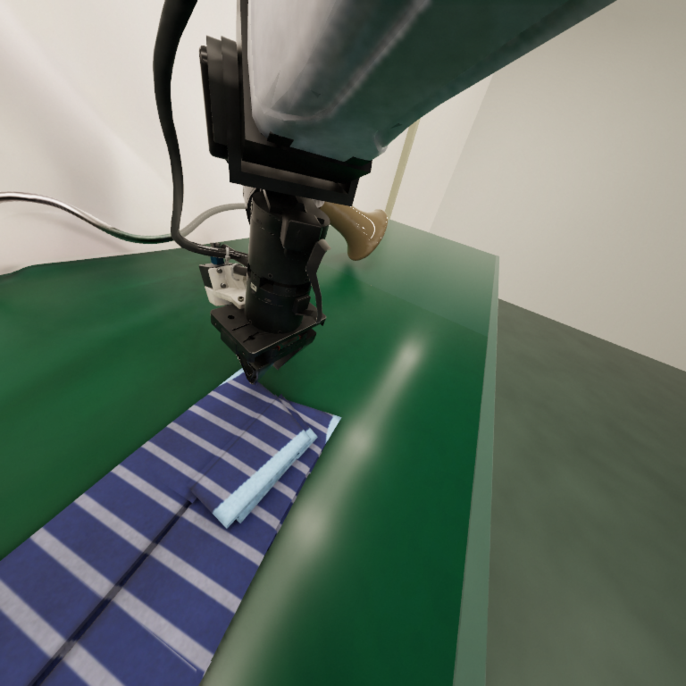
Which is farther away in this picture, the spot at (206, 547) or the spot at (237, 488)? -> the spot at (237, 488)
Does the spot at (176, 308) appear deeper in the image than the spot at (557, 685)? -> no
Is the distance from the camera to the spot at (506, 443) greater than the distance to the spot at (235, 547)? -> yes
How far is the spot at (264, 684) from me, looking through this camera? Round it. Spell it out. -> fifteen centimetres
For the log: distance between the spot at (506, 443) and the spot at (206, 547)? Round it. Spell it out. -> one hundred fifty-seven centimetres
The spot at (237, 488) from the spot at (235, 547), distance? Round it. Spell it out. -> four centimetres
